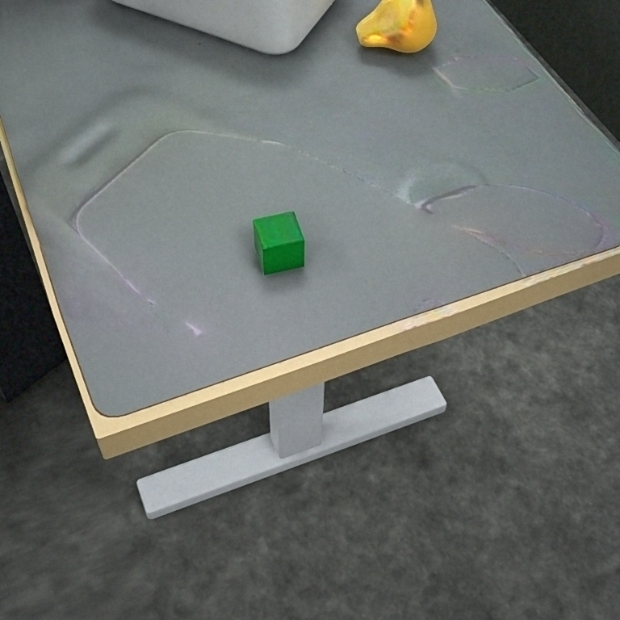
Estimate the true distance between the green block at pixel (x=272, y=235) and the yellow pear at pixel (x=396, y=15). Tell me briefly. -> I get 13.4 inches.
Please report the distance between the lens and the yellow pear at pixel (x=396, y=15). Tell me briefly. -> That's 41.0 inches.
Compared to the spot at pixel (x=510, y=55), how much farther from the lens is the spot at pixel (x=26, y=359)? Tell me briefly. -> Looks like 21.9 inches.
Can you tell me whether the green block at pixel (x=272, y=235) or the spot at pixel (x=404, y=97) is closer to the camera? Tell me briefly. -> The green block at pixel (x=272, y=235) is nearer the lens.
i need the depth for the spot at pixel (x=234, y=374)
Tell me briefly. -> I'd say 32.6 inches.
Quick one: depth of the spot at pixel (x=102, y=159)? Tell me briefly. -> About 38.8 inches.
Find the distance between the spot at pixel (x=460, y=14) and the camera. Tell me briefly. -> The spot at pixel (x=460, y=14) sits about 45.0 inches away.
